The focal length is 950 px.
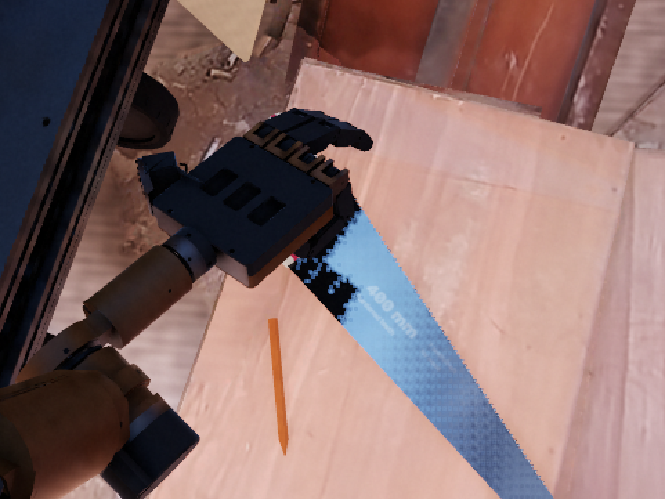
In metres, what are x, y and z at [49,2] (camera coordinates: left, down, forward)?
(0.274, -0.239, 0.908)

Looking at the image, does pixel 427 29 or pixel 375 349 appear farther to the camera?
pixel 427 29

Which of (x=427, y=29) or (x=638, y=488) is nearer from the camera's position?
(x=638, y=488)

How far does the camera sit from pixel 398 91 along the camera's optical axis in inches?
45.12

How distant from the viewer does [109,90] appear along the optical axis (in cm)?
97.9

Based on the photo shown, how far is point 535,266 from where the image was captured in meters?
1.064

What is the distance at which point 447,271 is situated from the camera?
3.501 feet

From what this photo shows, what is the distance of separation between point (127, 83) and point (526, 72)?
1.720 feet

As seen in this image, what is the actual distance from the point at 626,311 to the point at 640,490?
191 mm

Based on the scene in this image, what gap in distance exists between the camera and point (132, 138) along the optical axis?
1.267m

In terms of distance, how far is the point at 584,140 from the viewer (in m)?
1.112

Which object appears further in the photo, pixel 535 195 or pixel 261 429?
pixel 535 195

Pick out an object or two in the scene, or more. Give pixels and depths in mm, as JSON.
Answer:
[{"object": "orange pencil", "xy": [275, 369], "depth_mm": 1032}, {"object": "hand saw", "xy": [364, 260], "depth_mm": 1066}]

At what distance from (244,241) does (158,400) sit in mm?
161

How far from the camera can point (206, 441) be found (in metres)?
1.017

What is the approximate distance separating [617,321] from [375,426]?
292 millimetres

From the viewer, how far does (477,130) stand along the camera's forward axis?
1.123 metres

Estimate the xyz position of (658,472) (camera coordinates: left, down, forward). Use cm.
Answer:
(-33.5, 22.9, 99.4)
